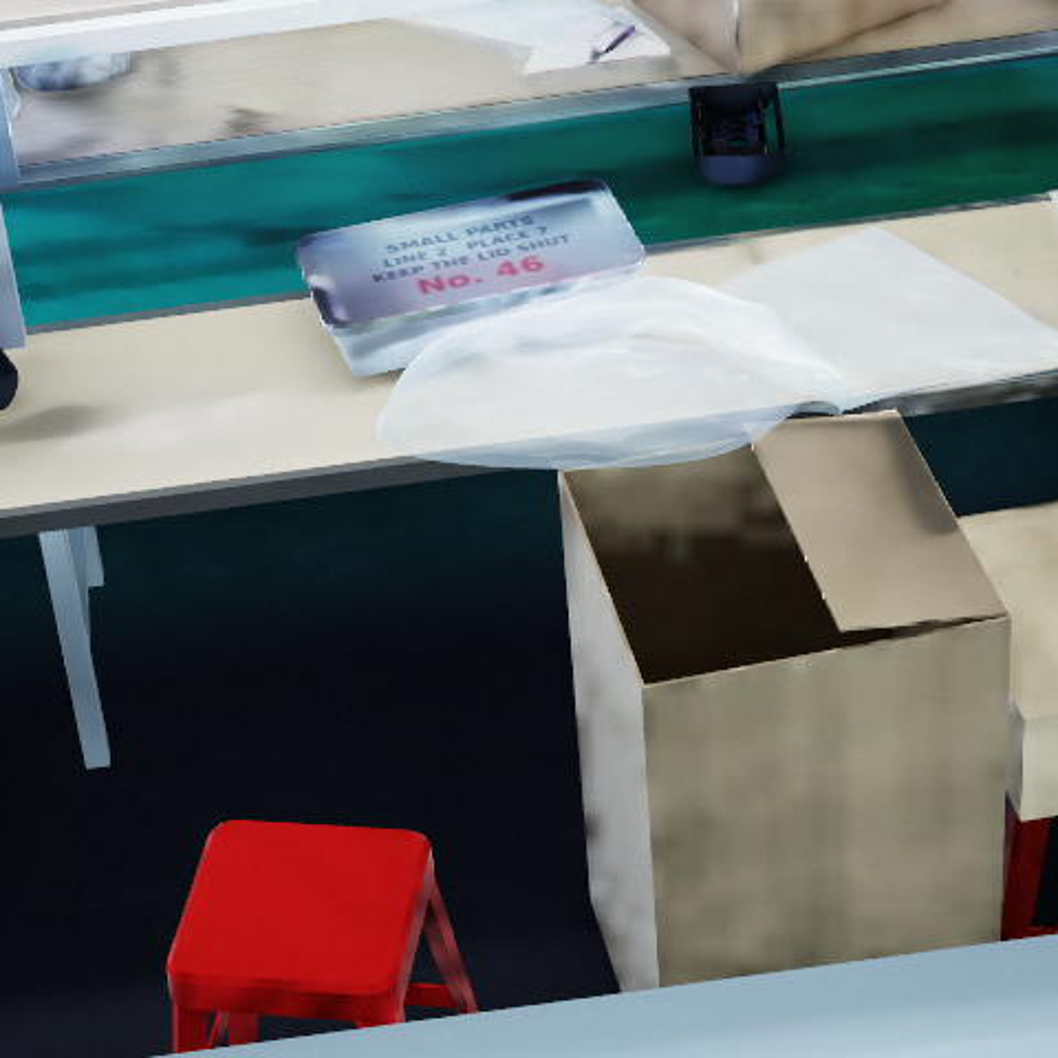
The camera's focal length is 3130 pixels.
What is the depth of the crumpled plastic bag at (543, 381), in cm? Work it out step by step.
Actual size ≈ 53.5 cm
Edges: (390, 397), (817, 354)
Size in pixels = sqrt((817 - 390)^2 + (397 - 354)^2) = 429 px
Depth = focal length * actual size / size in pixels = 3130 * 53.5 / 429 = 390.3 cm
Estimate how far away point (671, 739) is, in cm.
355.5
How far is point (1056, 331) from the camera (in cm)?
394.5
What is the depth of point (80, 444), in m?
3.95
